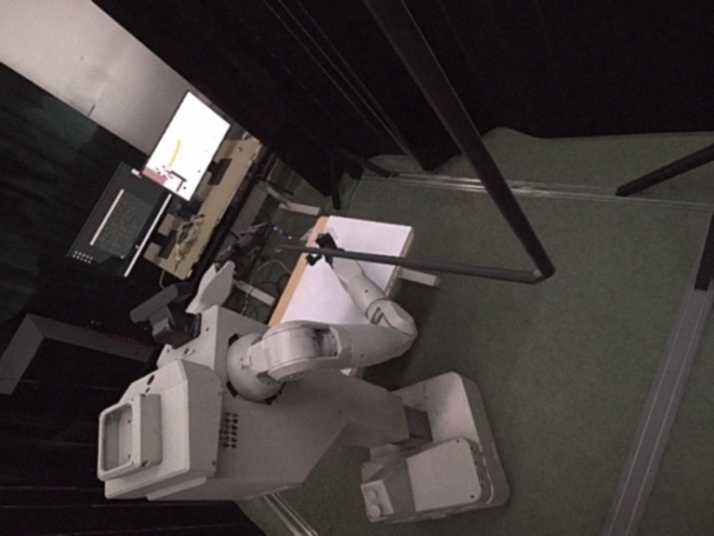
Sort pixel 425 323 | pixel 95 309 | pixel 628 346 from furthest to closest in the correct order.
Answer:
1. pixel 95 309
2. pixel 425 323
3. pixel 628 346

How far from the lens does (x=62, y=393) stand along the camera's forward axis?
2.211m

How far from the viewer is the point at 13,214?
8.149ft

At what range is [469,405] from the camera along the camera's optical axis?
5.420 feet

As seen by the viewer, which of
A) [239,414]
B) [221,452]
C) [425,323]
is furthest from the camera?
[425,323]

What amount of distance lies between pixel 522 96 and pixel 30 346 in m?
2.828

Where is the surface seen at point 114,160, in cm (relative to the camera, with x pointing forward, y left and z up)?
(279.9, 165.9, 73.5)

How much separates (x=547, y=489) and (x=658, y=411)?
50.3cm

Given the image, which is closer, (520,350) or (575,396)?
(575,396)

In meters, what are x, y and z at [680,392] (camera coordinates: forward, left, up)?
(1.457, -1.155, -0.442)

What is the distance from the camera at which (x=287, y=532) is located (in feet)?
7.129

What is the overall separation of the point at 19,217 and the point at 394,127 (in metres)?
2.339

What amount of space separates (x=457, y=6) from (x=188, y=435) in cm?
185.4

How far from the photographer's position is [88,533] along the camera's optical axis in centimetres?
160.5

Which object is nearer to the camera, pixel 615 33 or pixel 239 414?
pixel 239 414

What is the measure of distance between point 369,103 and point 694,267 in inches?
64.70

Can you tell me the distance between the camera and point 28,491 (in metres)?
1.738

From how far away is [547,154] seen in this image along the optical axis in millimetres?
2184

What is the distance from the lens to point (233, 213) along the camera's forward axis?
7.721 ft

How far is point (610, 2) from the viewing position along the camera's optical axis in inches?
55.33

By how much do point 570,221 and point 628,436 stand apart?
958mm

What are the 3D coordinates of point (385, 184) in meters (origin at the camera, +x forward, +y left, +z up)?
(2.826, -0.196, 0.575)

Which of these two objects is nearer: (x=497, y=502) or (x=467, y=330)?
(x=497, y=502)
